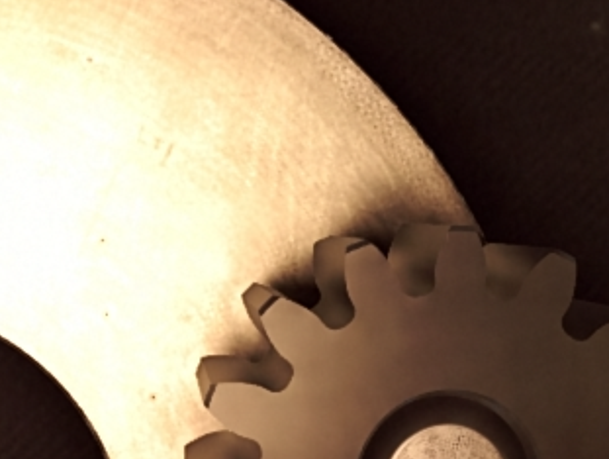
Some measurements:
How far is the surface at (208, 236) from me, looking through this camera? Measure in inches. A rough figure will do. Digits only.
6
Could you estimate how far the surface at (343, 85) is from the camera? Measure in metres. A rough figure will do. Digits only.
0.15
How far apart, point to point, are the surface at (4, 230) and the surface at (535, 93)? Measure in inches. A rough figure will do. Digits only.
2
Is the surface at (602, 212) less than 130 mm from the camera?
no
